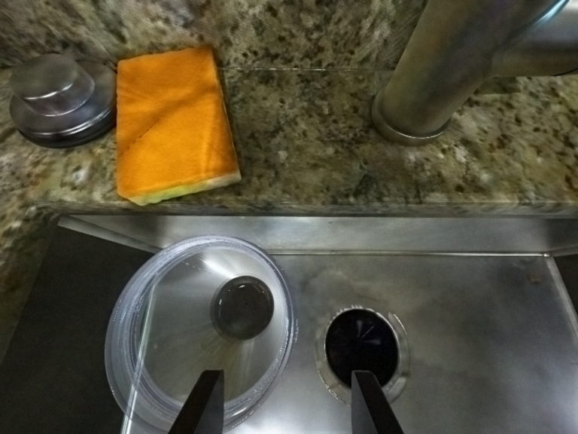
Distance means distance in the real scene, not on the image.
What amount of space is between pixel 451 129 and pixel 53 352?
33.6 cm

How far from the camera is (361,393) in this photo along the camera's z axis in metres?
0.060

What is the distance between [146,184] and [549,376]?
0.444 metres

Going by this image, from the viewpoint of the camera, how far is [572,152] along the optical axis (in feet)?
0.503

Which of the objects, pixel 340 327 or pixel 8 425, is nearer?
pixel 8 425

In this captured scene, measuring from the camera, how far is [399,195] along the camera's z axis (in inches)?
5.51

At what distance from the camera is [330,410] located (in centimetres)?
22.9

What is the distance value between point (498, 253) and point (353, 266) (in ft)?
0.650

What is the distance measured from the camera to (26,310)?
5.30 inches

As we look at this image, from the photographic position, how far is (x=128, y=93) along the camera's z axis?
143 millimetres

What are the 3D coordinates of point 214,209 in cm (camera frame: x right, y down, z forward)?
(-5.2, -0.6, 14.6)

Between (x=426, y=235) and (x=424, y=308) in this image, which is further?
(x=424, y=308)

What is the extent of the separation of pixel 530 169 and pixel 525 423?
0.914ft

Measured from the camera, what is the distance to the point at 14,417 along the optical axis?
0.423 feet

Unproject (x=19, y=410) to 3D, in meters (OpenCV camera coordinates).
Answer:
(-0.169, 0.121, 0.131)

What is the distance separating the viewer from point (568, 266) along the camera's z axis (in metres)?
0.261
